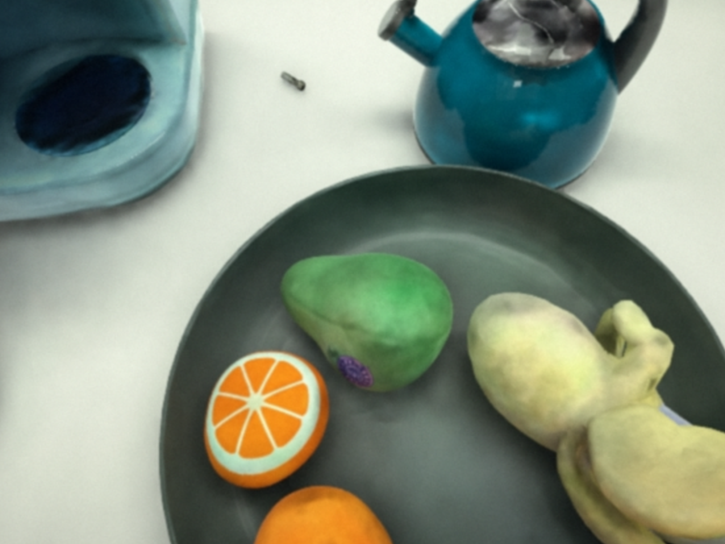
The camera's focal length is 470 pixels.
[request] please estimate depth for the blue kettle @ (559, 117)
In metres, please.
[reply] 0.248 metres
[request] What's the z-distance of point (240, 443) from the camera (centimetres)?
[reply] 19.0 centimetres
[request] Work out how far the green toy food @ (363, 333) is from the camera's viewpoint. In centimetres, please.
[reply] 19.7 centimetres
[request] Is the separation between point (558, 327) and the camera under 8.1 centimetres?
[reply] no
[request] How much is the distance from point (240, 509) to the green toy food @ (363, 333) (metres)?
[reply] 0.102 metres
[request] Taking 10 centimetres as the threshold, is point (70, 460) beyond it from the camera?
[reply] yes
